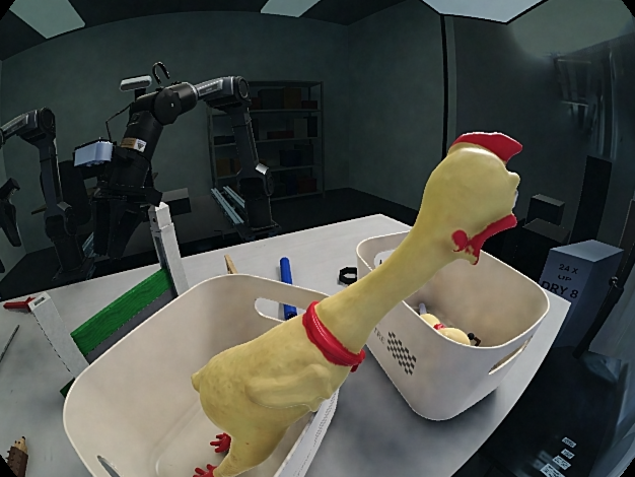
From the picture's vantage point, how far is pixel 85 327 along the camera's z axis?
239 mm

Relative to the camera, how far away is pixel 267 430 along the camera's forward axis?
13.4cm

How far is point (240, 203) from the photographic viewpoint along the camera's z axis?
3.575ft

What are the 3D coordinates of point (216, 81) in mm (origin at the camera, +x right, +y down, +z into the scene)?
(-211, -326, 459)

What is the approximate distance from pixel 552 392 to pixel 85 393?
2.425ft

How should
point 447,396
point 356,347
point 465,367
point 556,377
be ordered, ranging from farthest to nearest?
point 556,377 → point 447,396 → point 465,367 → point 356,347

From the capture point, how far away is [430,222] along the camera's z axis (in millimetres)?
131

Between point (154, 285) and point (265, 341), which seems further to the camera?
point (154, 285)

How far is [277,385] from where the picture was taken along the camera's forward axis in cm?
13.2

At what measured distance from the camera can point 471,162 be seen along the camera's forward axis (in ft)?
0.386

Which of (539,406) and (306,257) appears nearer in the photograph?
(539,406)

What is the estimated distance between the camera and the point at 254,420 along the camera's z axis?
132mm

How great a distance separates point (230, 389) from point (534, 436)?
52.6cm

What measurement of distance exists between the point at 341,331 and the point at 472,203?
99mm

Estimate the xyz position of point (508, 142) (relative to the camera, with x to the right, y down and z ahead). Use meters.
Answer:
(0.107, -0.053, 0.115)

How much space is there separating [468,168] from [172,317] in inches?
11.19

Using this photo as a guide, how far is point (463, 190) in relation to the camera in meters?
0.117
